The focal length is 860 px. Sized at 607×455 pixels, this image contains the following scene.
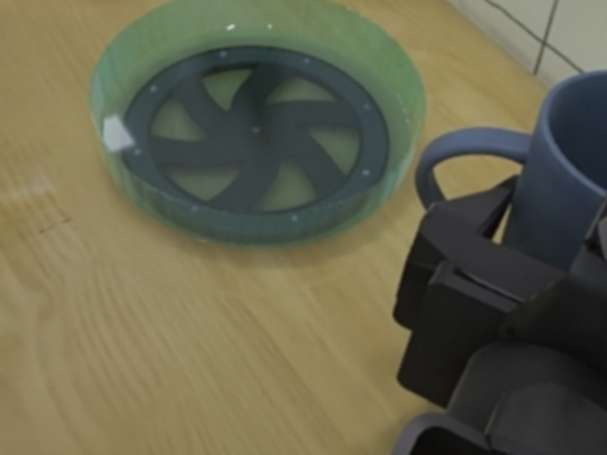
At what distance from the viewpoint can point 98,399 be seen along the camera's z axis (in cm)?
43.7

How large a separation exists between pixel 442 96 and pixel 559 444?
37.7 centimetres

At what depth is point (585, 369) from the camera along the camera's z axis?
287mm

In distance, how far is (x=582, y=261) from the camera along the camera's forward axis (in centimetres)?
26.4

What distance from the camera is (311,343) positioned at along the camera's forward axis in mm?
469

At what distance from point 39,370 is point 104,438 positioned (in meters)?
0.053

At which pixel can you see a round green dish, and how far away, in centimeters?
(300,100), 56.6 centimeters

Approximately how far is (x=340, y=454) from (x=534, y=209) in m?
0.165

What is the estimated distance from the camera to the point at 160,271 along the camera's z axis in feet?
1.606

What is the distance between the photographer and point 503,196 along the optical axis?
35.1cm

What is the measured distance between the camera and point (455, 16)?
659mm

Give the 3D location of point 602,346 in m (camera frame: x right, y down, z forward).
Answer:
(0.093, 0.037, 0.278)

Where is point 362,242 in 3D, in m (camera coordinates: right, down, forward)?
(0.034, 0.008, 0.515)

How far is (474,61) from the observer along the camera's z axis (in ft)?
2.058
